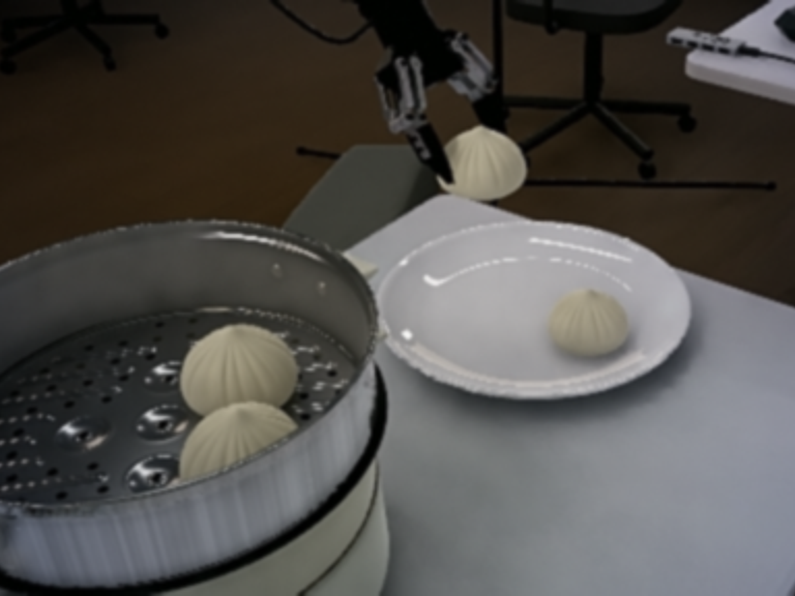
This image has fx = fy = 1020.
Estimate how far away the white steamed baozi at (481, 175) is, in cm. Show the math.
True size ~ 6.2 cm
Opposite edges: (476, 200), (491, 130)
Size in the image = sqrt((491 - 476)**2 + (200 - 130)**2) = 72 px
Depth = focal length * true size / size in the image = 1020 * 6.2 / 72 = 87.8 cm
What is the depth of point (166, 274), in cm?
78.0
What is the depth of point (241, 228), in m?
0.762
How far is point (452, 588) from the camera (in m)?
0.746
